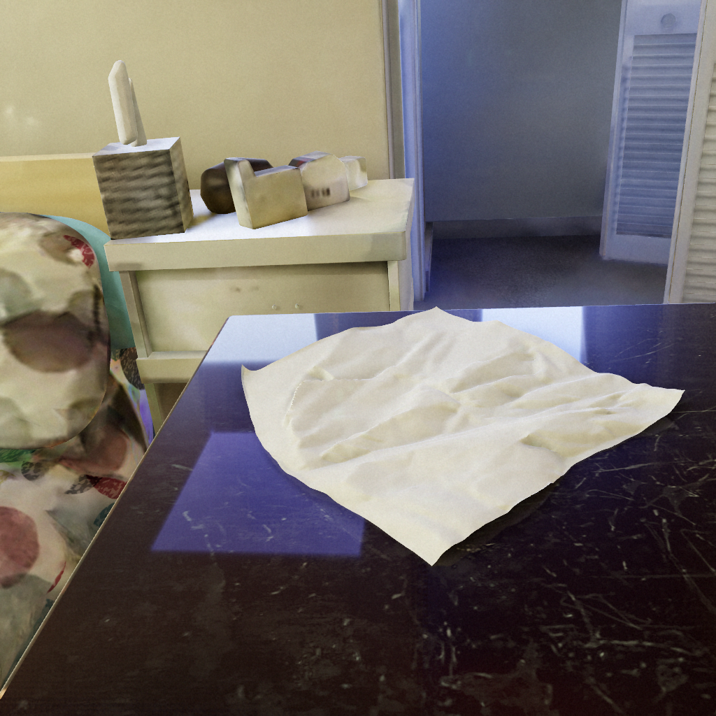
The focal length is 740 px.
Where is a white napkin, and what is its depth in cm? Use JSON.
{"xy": [326, 429], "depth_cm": 40.6}
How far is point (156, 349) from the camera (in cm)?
121.5
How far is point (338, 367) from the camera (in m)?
0.469
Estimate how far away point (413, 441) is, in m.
0.394
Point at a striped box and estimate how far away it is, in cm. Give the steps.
Location: (133, 203)
Edges: (120, 60), (151, 236)
Size in the image = sqrt((151 - 120)**2 + (236 - 60)**2) = 179 px
True size ~ 25.4 cm
Depth = focal length * true size / size in the image = 740 * 25.4 / 179 = 105.0 cm
